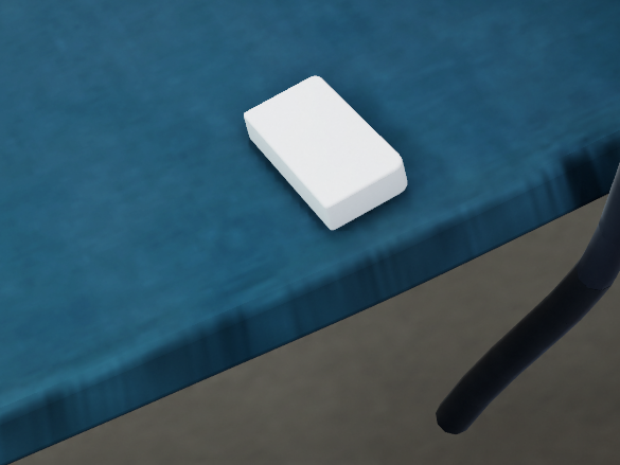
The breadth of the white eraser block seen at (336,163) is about 0.03 metres.
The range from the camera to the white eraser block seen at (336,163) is 1.25 metres.
